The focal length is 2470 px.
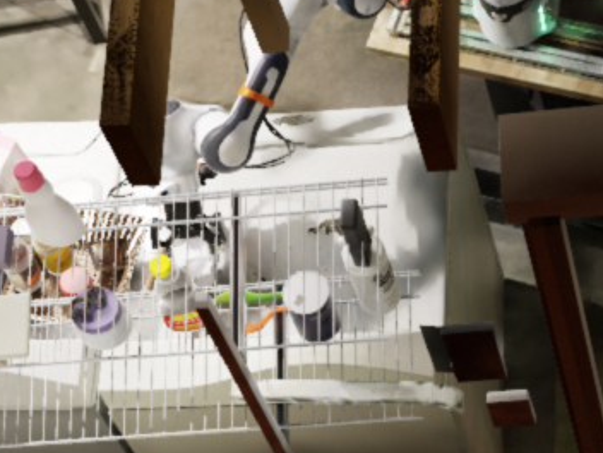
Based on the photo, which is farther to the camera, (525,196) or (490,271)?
(490,271)

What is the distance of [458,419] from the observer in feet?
16.185

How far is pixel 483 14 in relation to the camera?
5.160 m

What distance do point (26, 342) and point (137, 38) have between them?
3.389 ft

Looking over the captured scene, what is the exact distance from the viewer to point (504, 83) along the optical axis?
5.279m

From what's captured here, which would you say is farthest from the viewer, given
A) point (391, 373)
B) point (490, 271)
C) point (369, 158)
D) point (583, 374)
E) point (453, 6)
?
point (490, 271)

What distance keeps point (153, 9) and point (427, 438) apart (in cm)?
180.7

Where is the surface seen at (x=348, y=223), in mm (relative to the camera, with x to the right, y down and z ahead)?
(78, -4, 4119)

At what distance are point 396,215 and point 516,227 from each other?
1.016 m

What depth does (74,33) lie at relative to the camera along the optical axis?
21.067 feet

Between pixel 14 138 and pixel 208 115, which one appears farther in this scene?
pixel 14 138

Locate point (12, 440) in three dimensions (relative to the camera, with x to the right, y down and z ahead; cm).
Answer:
(-59.8, 44.2, 511.9)

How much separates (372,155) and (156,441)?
730 millimetres

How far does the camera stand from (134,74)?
3255 mm

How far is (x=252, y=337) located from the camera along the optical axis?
4774mm

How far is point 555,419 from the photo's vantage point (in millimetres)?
5678

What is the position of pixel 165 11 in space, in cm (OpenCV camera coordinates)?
(-18.9, -29.8, 343.6)

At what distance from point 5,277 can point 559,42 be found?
1261 mm

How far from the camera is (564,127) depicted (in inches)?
133.74

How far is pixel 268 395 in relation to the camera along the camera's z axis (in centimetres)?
445.2

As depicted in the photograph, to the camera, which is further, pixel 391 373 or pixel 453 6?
pixel 391 373

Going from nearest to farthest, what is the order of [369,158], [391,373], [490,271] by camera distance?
[391,373] < [369,158] < [490,271]

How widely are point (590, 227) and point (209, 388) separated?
132.2 cm
